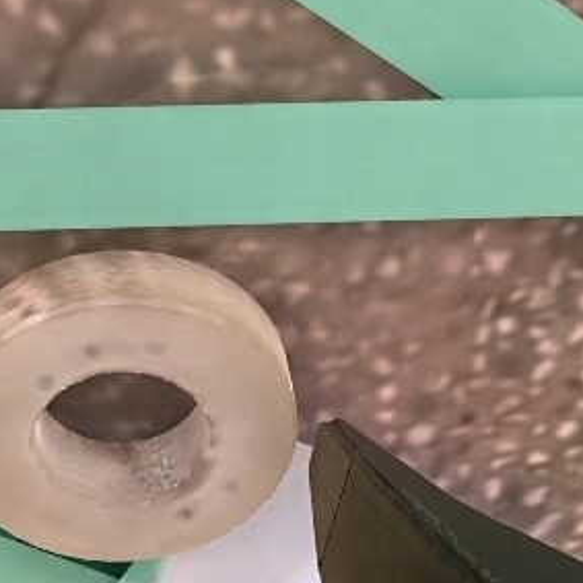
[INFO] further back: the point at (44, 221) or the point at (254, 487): the point at (254, 487)
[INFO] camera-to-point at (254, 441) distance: 6.0 in
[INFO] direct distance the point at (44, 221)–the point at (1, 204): 0.2 in
